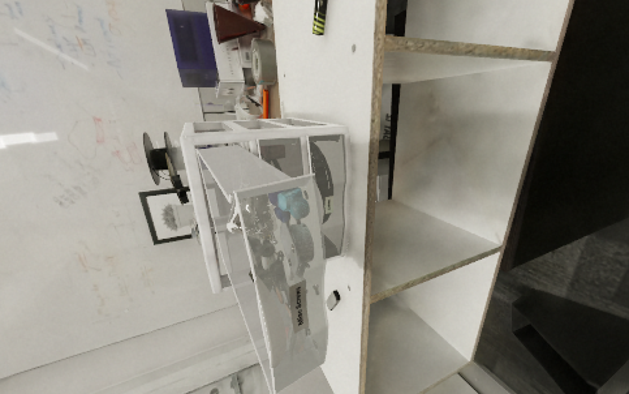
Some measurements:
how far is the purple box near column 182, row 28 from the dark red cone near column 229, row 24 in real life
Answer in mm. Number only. 156
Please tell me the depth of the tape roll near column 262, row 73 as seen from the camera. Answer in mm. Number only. 709
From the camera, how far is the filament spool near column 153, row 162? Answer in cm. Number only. 94.6
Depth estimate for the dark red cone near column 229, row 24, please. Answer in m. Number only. 0.692
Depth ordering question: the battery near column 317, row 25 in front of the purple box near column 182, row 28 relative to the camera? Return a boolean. True
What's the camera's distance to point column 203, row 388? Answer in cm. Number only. 115.8
